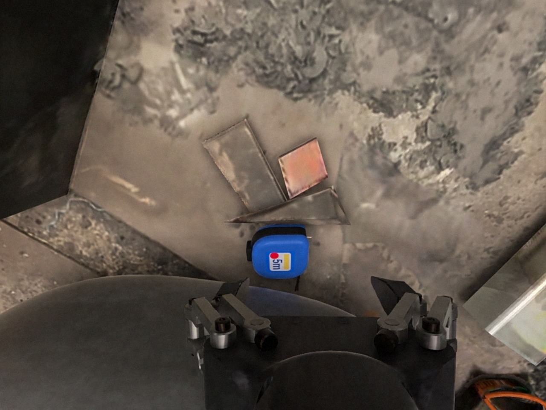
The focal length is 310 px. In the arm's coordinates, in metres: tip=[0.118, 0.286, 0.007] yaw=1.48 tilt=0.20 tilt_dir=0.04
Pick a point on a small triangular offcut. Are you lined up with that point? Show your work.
Small triangular offcut: pixel (330, 211)
Where the gripper would land: (301, 232)
Offset right in the picture ≈ 0.031 m
Offset up in the picture ≈ 0.019 m
Picture right, in the arm's axes = (cos(yaw), sin(yaw)) = (cos(1.48), sin(1.48)) = (0.091, 0.996)
Picture up, in the arm's axes = (-sin(yaw), cos(yaw)) = (-0.996, 0.091)
Move = offset right * picture right + offset up * picture up = 0.031 * (0.091, 0.996) + 0.019 * (-0.996, 0.091) = (-0.016, 0.033) m
Target = tip + move = (0.118, 0.286) + (-0.016, 0.033) = (0.102, 0.319) m
Length of the move = sqrt((-0.016)^2 + 0.033^2) = 0.037 m
Lined up (within 0.02 m)? 0.037 >= 0.02, so no
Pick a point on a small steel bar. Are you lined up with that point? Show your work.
Small steel bar: pixel (250, 173)
Where the gripper would land: (301, 232)
Offset right in the picture ≈ -0.051 m
Offset up in the picture ≈ 0.061 m
Picture right, in the arm's axes = (cos(yaw), sin(yaw)) = (cos(1.48), sin(1.48)) = (0.091, 0.996)
Picture up, in the arm's axes = (-sin(yaw), cos(yaw)) = (-0.996, 0.091)
Move = offset right * picture right + offset up * picture up = -0.051 * (0.091, 0.996) + 0.061 * (-0.996, 0.091) = (-0.065, -0.045) m
Target = tip + move = (0.118, 0.286) + (-0.065, -0.045) = (0.053, 0.241) m
Length of the move = sqrt((-0.065)^2 + (-0.045)^2) = 0.079 m
Lined up (within 0.02 m)? 0.079 >= 0.02, so no
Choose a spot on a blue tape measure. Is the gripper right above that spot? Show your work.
Blue tape measure: pixel (282, 256)
Where the gripper would land: (301, 232)
Offset right in the picture ≈ -0.020 m
Offset up in the picture ≈ -0.024 m
Picture right, in the arm's axes = (cos(yaw), sin(yaw)) = (cos(1.48), sin(1.48)) = (0.091, 0.996)
Picture up, in the arm's axes = (-sin(yaw), cos(yaw)) = (-0.996, 0.091)
Move = offset right * picture right + offset up * picture up = -0.020 * (0.091, 0.996) + (-0.024) * (-0.996, 0.091) = (0.022, -0.022) m
Target = tip + move = (0.118, 0.286) + (0.022, -0.022) = (0.140, 0.264) m
Length of the move = sqrt(0.022^2 + (-0.022)^2) = 0.031 m
Lined up (within 0.02 m)? 0.031 >= 0.02, so no
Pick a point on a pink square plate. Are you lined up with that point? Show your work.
Pink square plate: pixel (308, 165)
Where the gripper would land: (301, 232)
Offset right in the picture ≈ 0.009 m
Offset up in the picture ≈ 0.066 m
Picture right, in the arm's axes = (cos(yaw), sin(yaw)) = (cos(1.48), sin(1.48)) = (0.091, 0.996)
Picture up, in the arm's axes = (-sin(yaw), cos(yaw)) = (-0.996, 0.091)
Move = offset right * picture right + offset up * picture up = 0.009 * (0.091, 0.996) + 0.066 * (-0.996, 0.091) = (-0.065, 0.015) m
Target = tip + move = (0.118, 0.286) + (-0.065, 0.015) = (0.053, 0.301) m
Length of the move = sqrt((-0.065)^2 + 0.015^2) = 0.067 m
Lined up (within 0.02 m)? 0.067 >= 0.02, so no
